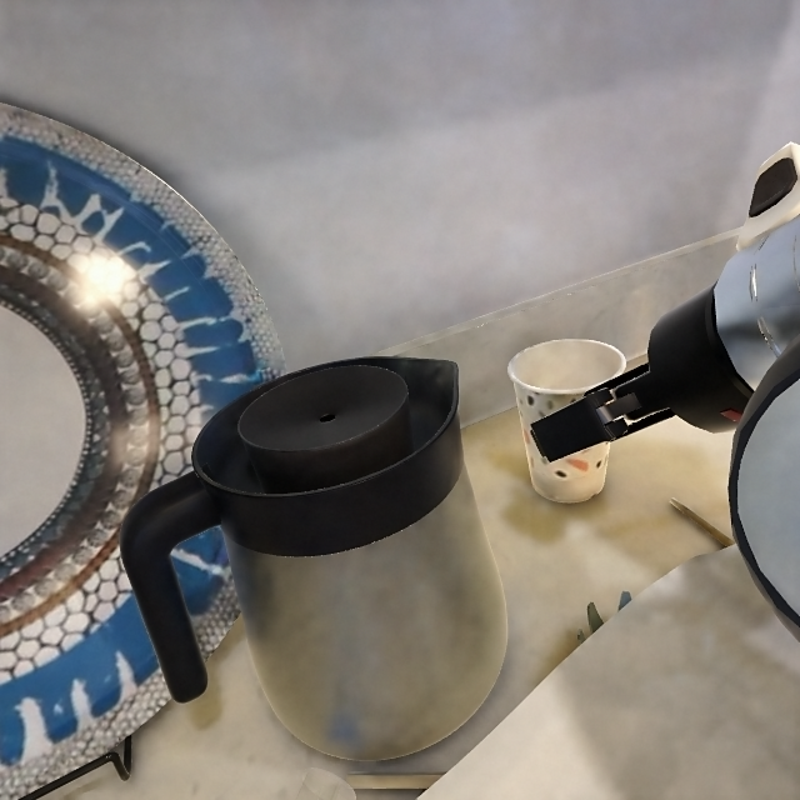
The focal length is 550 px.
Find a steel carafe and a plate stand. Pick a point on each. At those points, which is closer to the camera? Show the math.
Steel carafe: at (366, 565), depth ≈ 23.7 cm
Plate stand: at (91, 766), depth ≈ 28.4 cm
Depths: 23.7 < 28.4
Answer: steel carafe
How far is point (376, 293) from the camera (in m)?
0.511
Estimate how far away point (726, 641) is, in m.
0.274
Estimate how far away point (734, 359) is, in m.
0.239
